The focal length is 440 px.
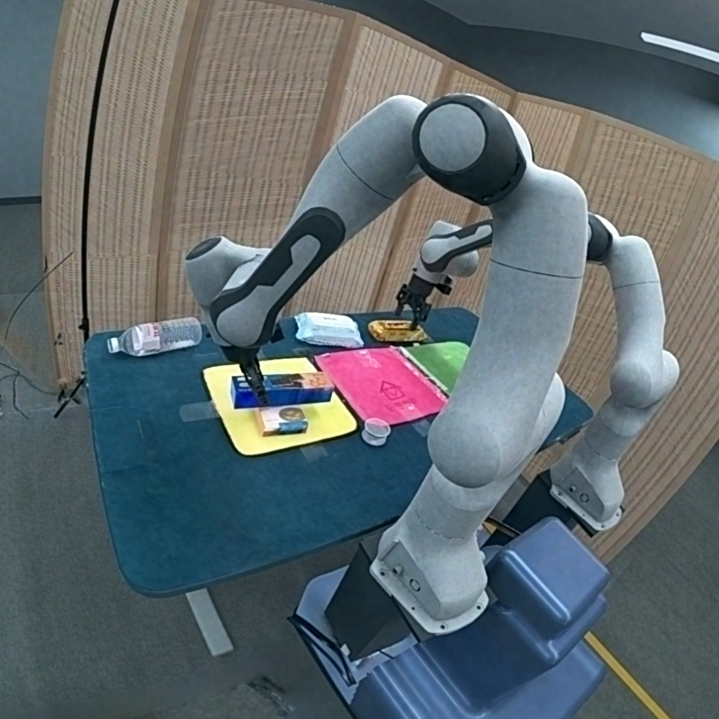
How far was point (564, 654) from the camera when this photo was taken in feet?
2.063

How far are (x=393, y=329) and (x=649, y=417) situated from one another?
76.4 centimetres

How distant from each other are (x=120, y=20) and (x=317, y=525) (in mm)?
1539

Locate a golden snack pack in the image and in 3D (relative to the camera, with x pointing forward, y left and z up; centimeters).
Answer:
(387, 332), at (130.1, -8.5, 8.1)

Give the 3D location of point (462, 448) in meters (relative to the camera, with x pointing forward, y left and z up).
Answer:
(0.435, -0.105, -0.092)

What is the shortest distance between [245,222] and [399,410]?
908 millimetres

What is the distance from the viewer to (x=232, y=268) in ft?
2.149

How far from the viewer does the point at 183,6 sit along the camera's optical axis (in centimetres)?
99.7

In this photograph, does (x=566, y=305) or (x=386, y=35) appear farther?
(x=386, y=35)

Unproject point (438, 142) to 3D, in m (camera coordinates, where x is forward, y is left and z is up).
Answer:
(0.369, -0.074, 0.202)

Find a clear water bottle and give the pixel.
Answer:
(138, 343)

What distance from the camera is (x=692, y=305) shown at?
4.129 ft

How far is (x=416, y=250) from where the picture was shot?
2.074 meters

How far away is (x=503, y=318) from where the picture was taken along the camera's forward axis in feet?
1.460

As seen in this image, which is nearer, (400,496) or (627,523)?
(400,496)

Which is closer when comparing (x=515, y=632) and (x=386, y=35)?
(x=515, y=632)

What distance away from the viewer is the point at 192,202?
1408 millimetres

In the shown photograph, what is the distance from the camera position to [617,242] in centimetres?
77.8

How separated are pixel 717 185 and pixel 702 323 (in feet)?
1.653

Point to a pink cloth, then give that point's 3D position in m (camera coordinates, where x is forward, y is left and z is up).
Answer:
[398, 398], at (1.091, -0.098, -0.098)
